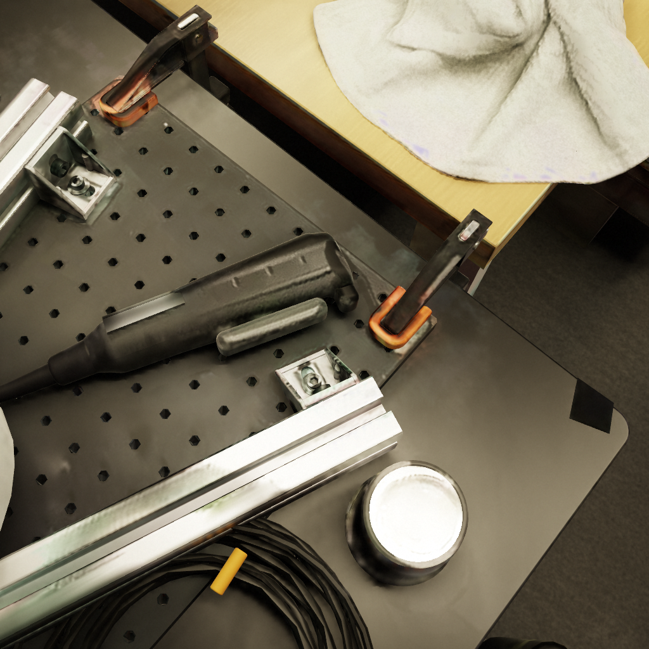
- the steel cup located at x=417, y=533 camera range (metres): 0.381
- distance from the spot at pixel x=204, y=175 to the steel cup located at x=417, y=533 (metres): 0.288
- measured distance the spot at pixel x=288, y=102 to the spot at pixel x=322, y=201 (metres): 0.099
